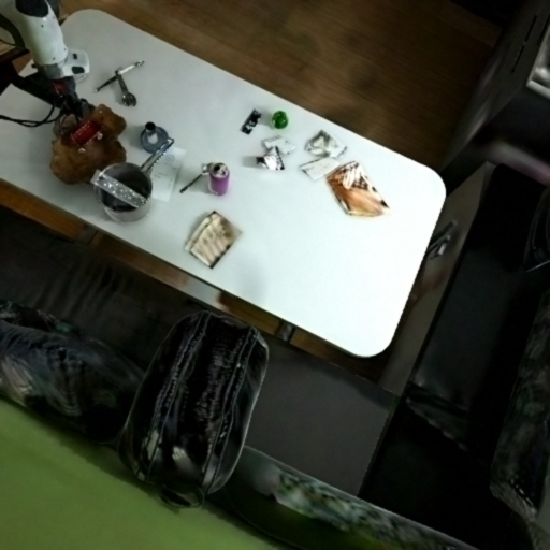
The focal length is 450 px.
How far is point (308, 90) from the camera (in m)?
2.637
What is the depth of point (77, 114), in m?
1.314
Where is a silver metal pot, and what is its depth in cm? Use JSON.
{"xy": [132, 173], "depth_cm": 146.8}
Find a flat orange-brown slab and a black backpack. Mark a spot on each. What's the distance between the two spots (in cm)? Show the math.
Flat orange-brown slab: pixel (361, 189), depth ≈ 161.9 cm
Black backpack: pixel (193, 399), depth ≈ 119.8 cm
Gap in the image plane ≈ 81.9 cm
Depth gap = 161.9 - 119.8 = 42.1 cm
Total distance = √(gap in the image plane² + depth gap²) = √(81.9² + 42.1²) = 92.1 cm
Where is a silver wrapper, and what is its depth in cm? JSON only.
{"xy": [125, 191], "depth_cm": 143.5}
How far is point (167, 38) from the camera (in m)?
2.604
